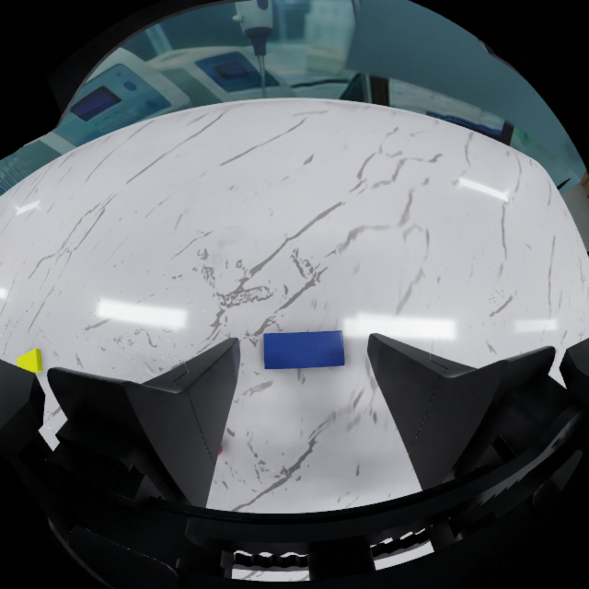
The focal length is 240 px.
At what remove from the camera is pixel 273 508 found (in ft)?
0.34

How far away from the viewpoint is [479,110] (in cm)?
30.6

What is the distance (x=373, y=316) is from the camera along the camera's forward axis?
0.14m

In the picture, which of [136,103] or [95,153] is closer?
[95,153]

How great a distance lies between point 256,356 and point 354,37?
1.511 feet

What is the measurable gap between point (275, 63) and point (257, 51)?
42 mm

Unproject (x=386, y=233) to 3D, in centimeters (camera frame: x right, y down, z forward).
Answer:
(6.5, -4.3, 15.9)

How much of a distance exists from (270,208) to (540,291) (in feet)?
0.88

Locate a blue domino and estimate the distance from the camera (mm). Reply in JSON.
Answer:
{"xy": [275, 347], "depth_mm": 127}

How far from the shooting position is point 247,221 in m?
0.16

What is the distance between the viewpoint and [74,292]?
0.14m

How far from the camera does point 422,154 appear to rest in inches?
7.58

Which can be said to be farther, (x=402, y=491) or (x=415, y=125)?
(x=415, y=125)

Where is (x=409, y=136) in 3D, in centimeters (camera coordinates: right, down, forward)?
(12.4, -17.0, 20.1)

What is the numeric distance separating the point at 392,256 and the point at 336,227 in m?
0.04

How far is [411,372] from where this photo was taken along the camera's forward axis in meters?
0.07

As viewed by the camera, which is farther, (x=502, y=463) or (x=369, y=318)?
(x=369, y=318)

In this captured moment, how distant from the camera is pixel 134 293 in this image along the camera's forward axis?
0.464ft
